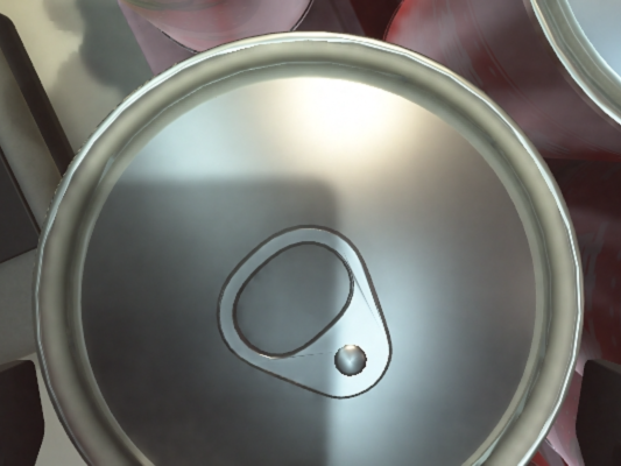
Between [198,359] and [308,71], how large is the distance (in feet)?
0.147

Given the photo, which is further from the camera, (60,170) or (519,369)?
(60,170)

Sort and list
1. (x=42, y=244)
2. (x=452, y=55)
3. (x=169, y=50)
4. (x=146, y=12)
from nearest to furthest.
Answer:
(x=42, y=244) < (x=452, y=55) < (x=146, y=12) < (x=169, y=50)

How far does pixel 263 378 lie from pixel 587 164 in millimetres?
140

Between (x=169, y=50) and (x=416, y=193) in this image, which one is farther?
(x=169, y=50)

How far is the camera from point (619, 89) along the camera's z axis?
10.8 centimetres

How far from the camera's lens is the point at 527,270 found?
0.109 metres

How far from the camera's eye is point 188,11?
20.4 cm

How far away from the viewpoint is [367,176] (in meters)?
0.105

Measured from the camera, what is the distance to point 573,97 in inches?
4.45

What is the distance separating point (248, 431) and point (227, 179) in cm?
3.8

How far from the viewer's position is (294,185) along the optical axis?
0.105 meters

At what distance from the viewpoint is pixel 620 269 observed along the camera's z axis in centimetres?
15.4

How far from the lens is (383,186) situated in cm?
10.5

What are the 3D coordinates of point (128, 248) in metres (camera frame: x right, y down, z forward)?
(-0.026, 0.002, 0.107)

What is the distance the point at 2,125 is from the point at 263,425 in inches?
39.08

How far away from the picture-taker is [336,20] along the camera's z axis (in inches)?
12.39

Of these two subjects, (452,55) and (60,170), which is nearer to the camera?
(452,55)

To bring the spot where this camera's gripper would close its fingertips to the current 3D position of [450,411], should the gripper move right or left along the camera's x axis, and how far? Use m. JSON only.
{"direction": "right", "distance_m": 0.021}

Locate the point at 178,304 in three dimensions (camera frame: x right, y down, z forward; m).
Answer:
(-0.019, 0.010, 0.107)

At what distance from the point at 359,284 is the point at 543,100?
2.00 inches

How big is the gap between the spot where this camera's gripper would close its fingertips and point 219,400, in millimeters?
18

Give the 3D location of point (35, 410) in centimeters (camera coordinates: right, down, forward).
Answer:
(-4.4, 2.9, 11.9)

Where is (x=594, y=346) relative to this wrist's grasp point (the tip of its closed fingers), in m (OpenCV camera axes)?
(0.065, 0.000, 0.047)

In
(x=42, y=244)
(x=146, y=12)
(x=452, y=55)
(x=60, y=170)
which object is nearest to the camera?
(x=42, y=244)

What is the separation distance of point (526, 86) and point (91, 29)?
1.146m
